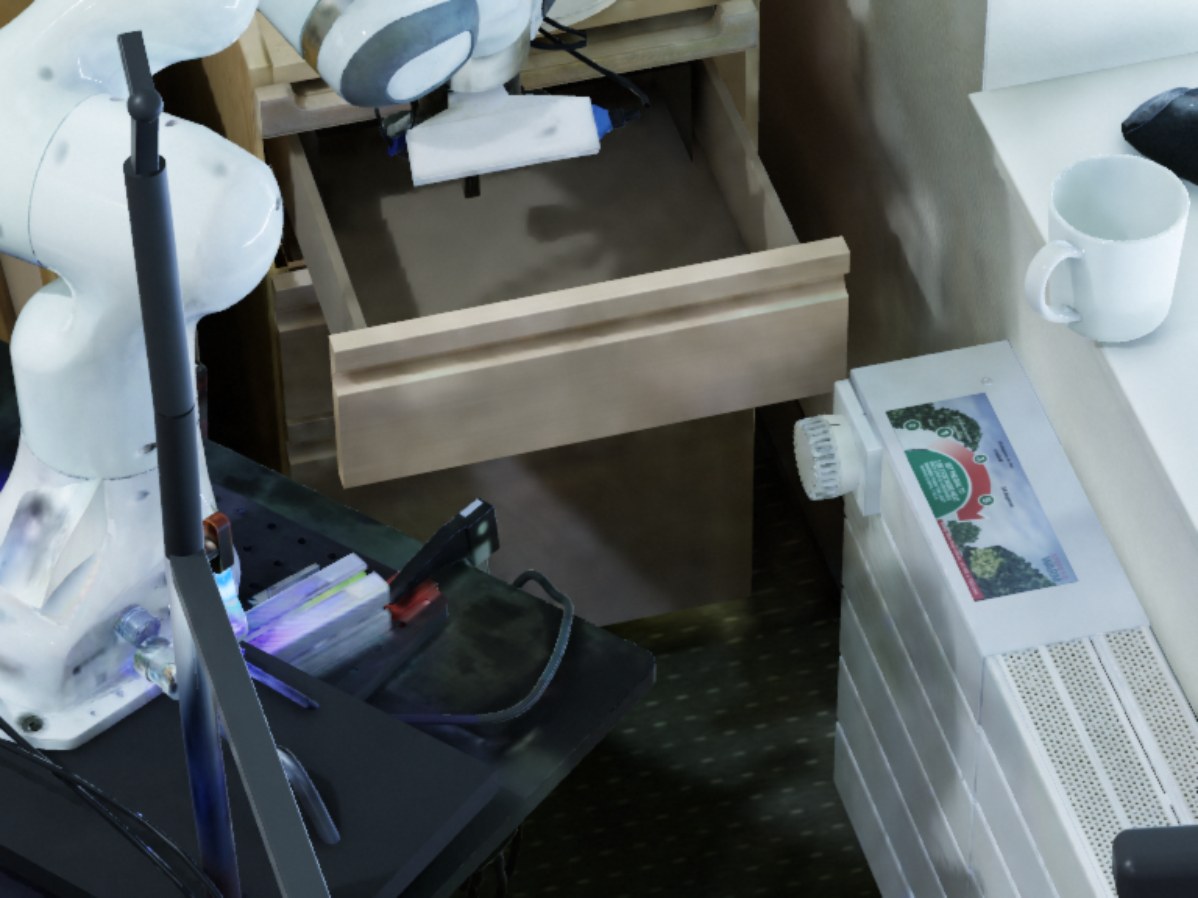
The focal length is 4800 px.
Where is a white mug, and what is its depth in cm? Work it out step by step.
Position in the image: (1120, 290)
Edge pixels: (1086, 338), (1131, 156)
Apparent size = √((1131 - 1086)² + (338 - 156)²) = 187 px
Actual size ≈ 12.6 cm
Depth = focal length · actual size / apparent size = 4800 · 12.6 / 187 = 323.4 cm
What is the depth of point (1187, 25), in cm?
343.6
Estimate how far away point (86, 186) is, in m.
2.77
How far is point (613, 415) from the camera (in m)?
3.52
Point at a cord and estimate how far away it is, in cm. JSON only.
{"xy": [545, 582], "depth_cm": 313.0}
